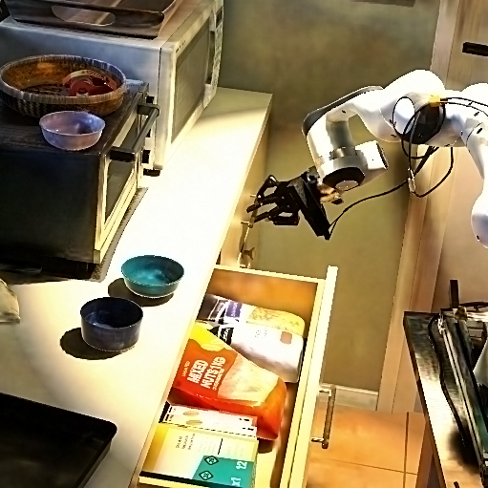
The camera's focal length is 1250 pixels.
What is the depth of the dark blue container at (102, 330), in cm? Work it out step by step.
Actual size ≈ 10.3 cm
Opposite edges: (81, 324), (142, 324)
Size in the image = 142 - 81 = 61 px
Depth = focal length * actual size / size in the image = 1250 * 10.3 / 61 = 211.1 cm
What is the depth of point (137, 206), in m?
2.623
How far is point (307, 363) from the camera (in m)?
2.241
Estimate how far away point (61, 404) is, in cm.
195.1
